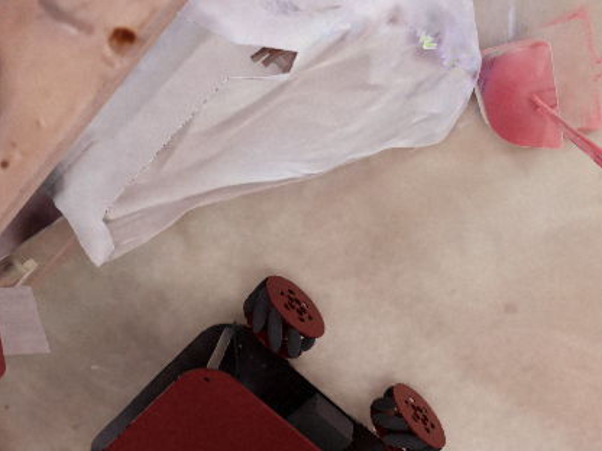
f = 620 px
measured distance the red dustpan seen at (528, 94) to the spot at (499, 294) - 476 mm.
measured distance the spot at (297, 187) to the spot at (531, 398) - 751 mm.
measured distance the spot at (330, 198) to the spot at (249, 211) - 182 mm.
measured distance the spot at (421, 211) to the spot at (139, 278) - 666 mm.
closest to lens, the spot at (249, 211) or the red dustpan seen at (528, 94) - The red dustpan seen at (528, 94).
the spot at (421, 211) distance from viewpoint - 1326 mm.
